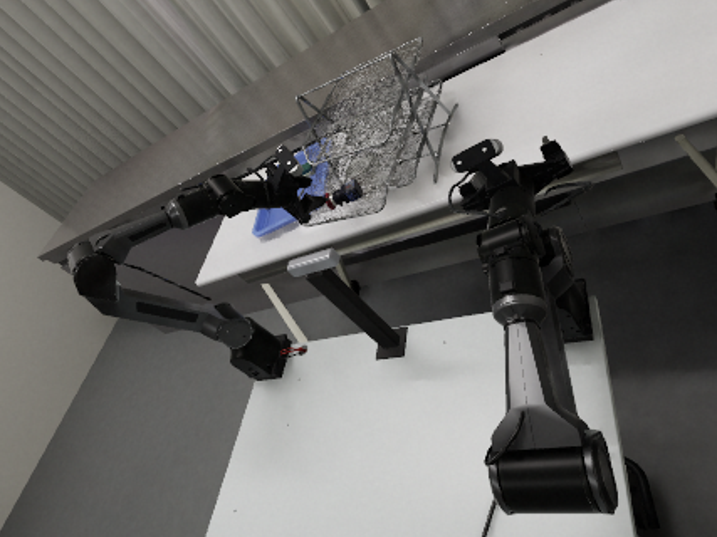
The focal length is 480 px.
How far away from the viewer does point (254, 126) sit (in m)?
1.735

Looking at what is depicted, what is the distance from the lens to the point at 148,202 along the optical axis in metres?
1.967

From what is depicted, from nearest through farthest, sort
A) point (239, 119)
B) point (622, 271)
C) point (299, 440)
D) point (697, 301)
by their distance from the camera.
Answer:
point (299, 440), point (697, 301), point (622, 271), point (239, 119)

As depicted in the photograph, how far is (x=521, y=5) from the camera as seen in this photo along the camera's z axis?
1.142 metres

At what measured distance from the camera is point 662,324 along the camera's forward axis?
1418 millimetres

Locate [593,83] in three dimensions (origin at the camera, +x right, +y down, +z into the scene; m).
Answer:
(0.482, -0.384, 0.988)

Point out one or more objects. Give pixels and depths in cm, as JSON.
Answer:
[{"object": "silver mesh rack", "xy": [415, 101], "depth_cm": 108.1}]

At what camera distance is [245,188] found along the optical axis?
86.8 centimetres

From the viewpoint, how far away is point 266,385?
1.016 meters

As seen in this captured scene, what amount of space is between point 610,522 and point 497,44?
3.624 feet

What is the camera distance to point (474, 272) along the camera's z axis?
6.283ft

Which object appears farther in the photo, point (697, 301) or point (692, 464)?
point (697, 301)

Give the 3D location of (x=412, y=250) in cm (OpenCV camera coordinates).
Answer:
(21.6, -7.6, 197.7)

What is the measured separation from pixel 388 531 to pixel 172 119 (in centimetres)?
229.0

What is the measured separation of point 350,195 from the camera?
1027 millimetres

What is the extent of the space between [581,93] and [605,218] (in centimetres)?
80.6

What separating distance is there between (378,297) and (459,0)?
1.210 m

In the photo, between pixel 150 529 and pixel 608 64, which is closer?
pixel 608 64
